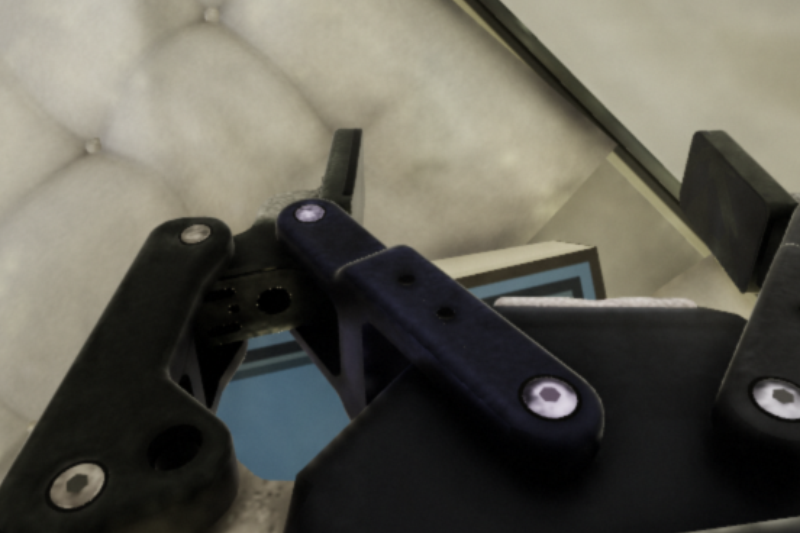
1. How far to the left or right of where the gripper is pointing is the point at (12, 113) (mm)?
left by 172 mm
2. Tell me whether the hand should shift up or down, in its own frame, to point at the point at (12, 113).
down
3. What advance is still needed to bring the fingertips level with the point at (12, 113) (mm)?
58 mm
